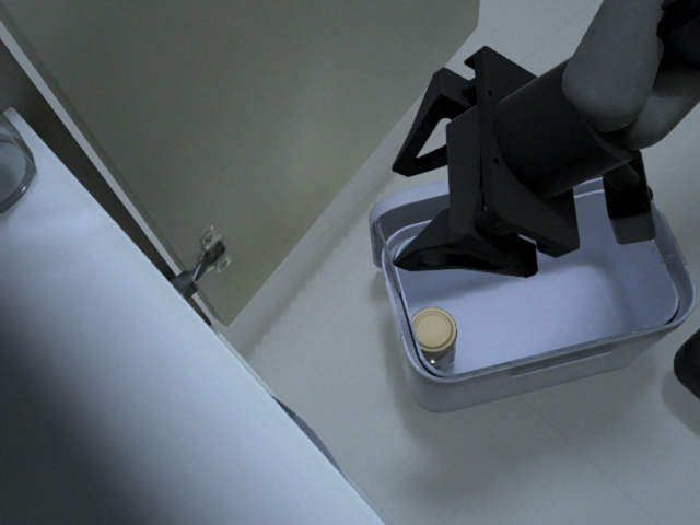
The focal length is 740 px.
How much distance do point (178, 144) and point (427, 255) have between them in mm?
191

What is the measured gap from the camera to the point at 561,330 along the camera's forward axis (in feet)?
2.545

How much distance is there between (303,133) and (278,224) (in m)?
0.094

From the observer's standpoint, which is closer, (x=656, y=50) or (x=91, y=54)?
(x=656, y=50)

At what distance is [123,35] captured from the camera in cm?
40.0

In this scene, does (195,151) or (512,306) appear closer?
(195,151)

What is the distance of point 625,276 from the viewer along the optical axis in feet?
2.475

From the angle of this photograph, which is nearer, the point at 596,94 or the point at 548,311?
the point at 596,94

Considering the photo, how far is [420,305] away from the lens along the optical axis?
80.1 centimetres

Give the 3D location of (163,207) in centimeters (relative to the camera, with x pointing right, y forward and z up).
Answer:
(-12.9, 51.5, 3.8)

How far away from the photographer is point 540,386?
0.735 meters

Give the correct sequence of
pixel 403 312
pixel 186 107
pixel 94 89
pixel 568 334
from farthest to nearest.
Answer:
pixel 568 334, pixel 403 312, pixel 186 107, pixel 94 89

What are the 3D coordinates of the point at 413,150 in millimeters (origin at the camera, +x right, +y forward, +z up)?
(38, 447, 67)

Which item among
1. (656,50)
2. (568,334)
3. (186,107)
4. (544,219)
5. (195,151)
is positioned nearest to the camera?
(656,50)

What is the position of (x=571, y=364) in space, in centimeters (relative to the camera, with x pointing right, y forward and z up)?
(19.9, 66.8, -9.2)

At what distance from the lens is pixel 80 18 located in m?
0.370

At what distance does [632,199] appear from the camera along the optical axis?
0.410 meters

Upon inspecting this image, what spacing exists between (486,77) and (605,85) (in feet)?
0.241

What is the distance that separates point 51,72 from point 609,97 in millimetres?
268

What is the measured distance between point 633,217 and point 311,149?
12.55 inches

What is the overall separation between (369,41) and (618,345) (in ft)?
1.099

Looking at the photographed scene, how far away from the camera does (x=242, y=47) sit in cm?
49.3

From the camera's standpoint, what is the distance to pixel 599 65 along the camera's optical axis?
32.0cm
